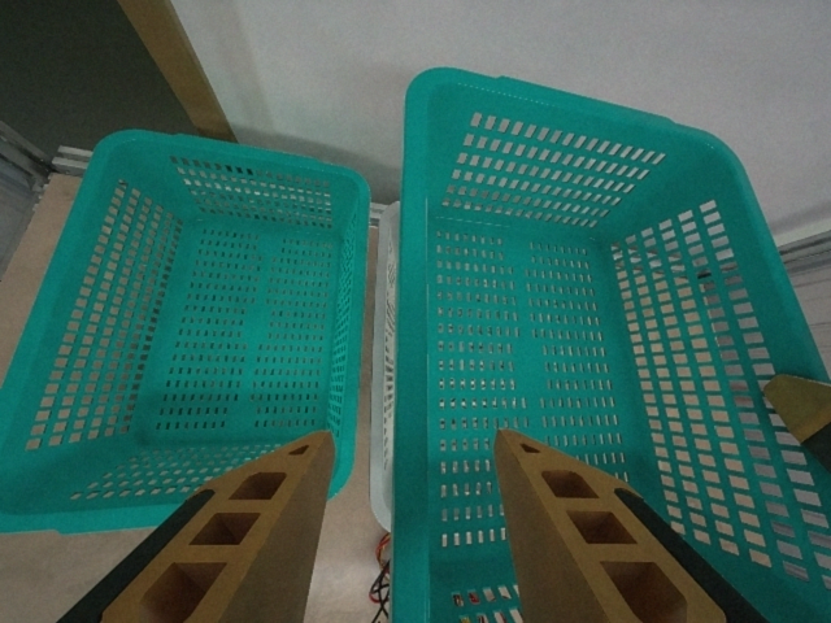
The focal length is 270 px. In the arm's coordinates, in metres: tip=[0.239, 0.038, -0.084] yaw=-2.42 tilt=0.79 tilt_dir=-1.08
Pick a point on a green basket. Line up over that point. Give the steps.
Green basket: pixel (423, 186)
Where the gripper would land: (411, 436)
Offset right in the image ≈ 0.007 m
Offset up in the image ≈ 0.119 m
Image right, in the arm's axes = (cos(yaw), sin(yaw)) = (cos(-2.42), sin(-2.42)) = (-0.751, -0.661)
Image up, in the arm's axes = (-sin(yaw), cos(yaw)) = (0.661, -0.751)
Move = offset right · image right + offset up · image up = 0.007 · (-0.751, -0.661) + 0.119 · (0.661, -0.751) = (0.073, -0.094) m
Target = tip + move = (0.239, 0.038) + (0.073, -0.094) = (0.312, -0.056) m
Length of the move = √(0.073² + (-0.094)²) = 0.119 m
Lined up already (within 0.02 m)? 0.119 ≥ 0.02, so no
